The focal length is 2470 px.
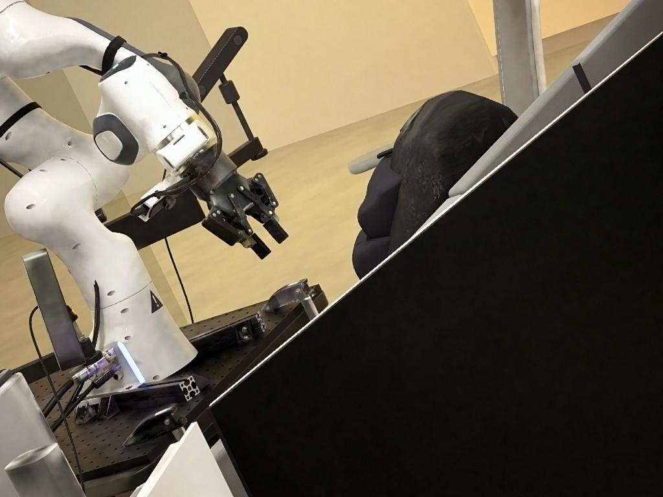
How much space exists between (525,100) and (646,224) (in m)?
3.230

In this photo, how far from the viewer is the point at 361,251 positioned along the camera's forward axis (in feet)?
9.773

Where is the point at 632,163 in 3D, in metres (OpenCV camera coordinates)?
(0.260, -0.073, 2.124)

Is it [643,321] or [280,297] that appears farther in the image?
[280,297]

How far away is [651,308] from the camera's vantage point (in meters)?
2.104

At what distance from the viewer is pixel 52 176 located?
3.845 meters

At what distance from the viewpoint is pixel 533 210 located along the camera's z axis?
2000 millimetres

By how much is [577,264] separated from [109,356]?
1.963 meters

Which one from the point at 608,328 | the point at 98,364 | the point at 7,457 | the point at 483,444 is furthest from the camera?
the point at 98,364

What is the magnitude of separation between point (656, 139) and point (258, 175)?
156.1 centimetres

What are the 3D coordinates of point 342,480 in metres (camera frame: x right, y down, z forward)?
(0.008, 0.166, 1.760)

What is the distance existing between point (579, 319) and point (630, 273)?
94 millimetres

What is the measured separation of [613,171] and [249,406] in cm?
52.6

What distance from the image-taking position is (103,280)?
3903 mm

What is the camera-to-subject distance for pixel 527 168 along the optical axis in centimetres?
200.4

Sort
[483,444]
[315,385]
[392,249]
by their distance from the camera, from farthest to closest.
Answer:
[392,249], [483,444], [315,385]

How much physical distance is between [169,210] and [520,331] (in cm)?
238.7

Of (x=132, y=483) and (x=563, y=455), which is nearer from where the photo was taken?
(x=563, y=455)

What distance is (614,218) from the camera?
2087 mm

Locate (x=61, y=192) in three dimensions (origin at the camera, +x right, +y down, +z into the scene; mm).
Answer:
(-420, -87, 3835)

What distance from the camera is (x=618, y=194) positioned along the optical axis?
82.58 inches

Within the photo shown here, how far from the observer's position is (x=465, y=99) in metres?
3.005
